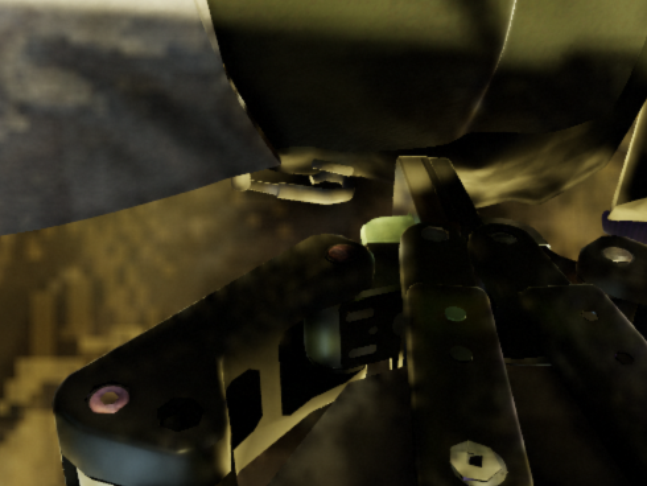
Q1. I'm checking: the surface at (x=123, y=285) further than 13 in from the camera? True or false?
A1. False

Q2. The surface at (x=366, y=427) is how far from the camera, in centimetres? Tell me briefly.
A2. The surface at (x=366, y=427) sits 9.1 cm from the camera.

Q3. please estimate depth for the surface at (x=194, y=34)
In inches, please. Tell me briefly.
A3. The camera sees the surface at (x=194, y=34) at a depth of 3.9 in.

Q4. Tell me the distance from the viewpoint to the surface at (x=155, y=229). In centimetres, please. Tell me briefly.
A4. Seen from the camera, the surface at (x=155, y=229) lies at a depth of 19.9 cm.

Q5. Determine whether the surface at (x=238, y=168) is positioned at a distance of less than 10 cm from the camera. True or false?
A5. False

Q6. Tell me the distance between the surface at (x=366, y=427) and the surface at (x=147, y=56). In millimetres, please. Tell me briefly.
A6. The straight-line distance between the surface at (x=366, y=427) and the surface at (x=147, y=56) is 59 mm.

